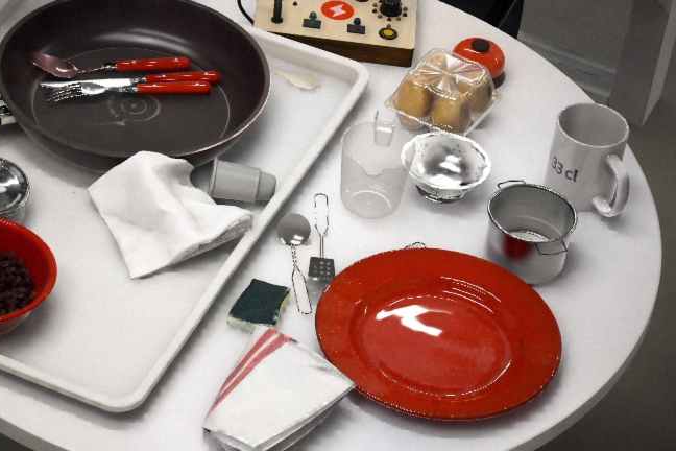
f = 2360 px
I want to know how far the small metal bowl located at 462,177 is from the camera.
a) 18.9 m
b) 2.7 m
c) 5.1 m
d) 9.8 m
b) 2.7 m
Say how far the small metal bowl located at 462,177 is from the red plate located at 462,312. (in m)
0.2 m
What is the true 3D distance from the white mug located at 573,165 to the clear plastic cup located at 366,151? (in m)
0.2 m
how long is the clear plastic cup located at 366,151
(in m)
0.1 m
